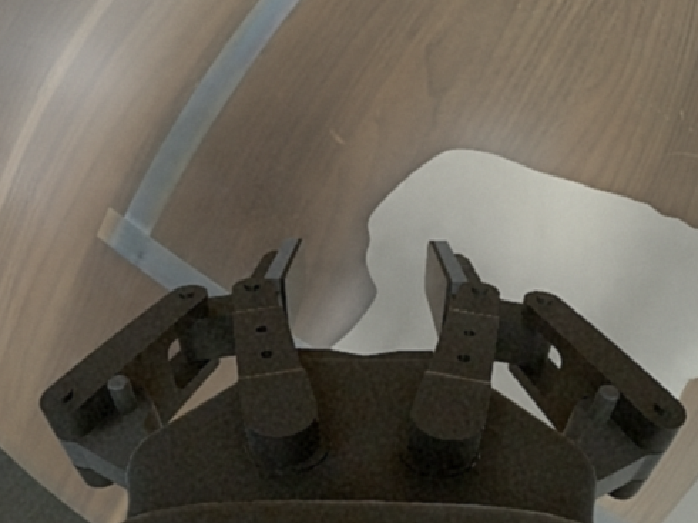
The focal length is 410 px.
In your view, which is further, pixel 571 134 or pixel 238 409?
pixel 571 134

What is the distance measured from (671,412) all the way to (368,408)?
62mm

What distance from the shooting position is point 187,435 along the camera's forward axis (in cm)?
6.3

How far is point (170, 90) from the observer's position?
0.178 meters

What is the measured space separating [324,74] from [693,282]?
25.4cm

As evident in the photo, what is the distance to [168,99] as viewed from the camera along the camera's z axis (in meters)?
0.178

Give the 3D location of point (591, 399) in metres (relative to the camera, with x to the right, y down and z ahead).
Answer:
(0.055, 0.032, 0.077)

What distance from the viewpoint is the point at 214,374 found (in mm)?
199

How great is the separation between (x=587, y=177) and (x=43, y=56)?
31.9 cm

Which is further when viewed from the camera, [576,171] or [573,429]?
[576,171]

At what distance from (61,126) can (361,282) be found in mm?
187

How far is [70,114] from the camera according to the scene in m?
0.177

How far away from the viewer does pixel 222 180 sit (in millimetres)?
185

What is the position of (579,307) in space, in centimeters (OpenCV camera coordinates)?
(12.3, 2.5, 19.3)

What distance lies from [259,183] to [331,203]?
35 millimetres

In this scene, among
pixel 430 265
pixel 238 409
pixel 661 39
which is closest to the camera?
pixel 238 409

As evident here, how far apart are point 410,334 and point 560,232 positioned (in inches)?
3.62

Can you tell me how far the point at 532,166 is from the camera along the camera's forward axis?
186mm

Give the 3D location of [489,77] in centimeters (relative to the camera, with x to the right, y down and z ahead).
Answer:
(7.0, -9.1, 17.9)

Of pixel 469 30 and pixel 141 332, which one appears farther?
pixel 469 30

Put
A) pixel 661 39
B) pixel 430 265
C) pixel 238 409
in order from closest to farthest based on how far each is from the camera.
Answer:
pixel 238 409 → pixel 430 265 → pixel 661 39

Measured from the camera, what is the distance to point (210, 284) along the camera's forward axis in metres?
0.192

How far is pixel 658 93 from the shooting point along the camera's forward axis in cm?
18.0
